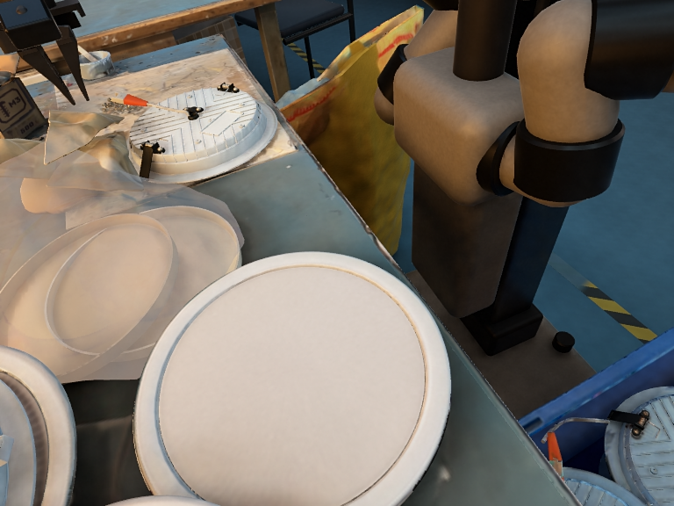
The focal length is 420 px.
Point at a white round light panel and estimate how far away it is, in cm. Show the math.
Position in the image: (212, 126)
Edges: (128, 139), (277, 127)
Size in the image = sqrt((277 - 128)^2 + (139 - 127)^2) = 149 px
Actual size ≈ 15.9 cm
Distance from the camera = focal length * actual size / size in the image = 420 * 15.9 / 149 = 44.8 cm
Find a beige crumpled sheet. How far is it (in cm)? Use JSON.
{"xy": [58, 140], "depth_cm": 37.4}
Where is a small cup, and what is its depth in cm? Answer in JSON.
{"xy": [99, 68], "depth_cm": 62.8}
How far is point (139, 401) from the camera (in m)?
0.23
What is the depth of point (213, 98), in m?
0.49
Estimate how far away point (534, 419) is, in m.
0.41
